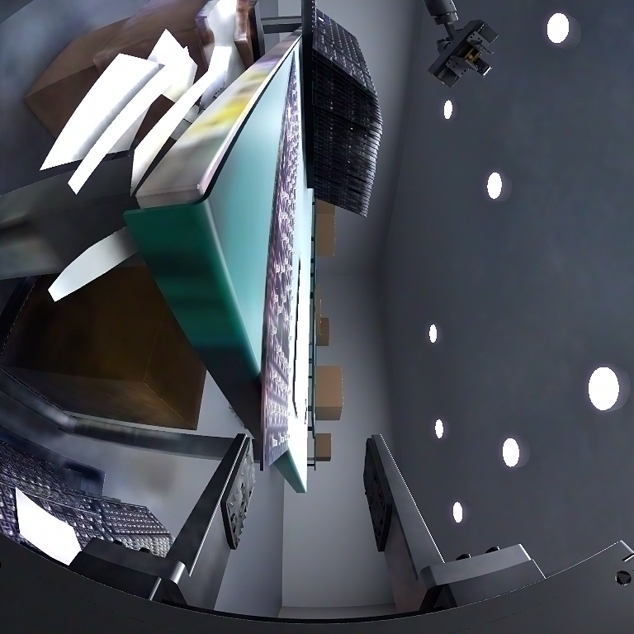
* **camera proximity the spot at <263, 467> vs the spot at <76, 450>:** spot at <263, 467>
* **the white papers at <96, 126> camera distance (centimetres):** 7.1
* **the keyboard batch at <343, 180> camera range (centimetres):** 56.9
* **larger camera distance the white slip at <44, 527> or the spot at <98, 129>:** white slip at <44, 527>
